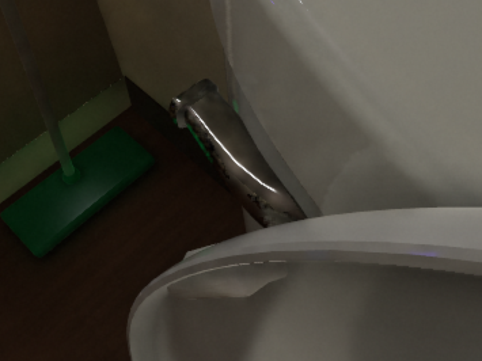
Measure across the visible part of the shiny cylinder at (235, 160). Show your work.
Physical size ≈ 1.3 cm
Edge pixels: (218, 174), (256, 145)
Apparent size = √((256 - 218)² + (174 - 145)²) = 48 px
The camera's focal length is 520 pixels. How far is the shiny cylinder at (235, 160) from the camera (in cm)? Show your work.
Distance = focal length × physical size / apparent size = 520 × 1.3 / 48 = 14.1 cm
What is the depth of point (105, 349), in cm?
78.5
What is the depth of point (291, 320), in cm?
10.4
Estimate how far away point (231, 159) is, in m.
0.139
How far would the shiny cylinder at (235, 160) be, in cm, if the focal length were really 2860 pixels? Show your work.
Distance = focal length × physical size / apparent size = 2860 × 1.3 / 48 = 77.5 cm
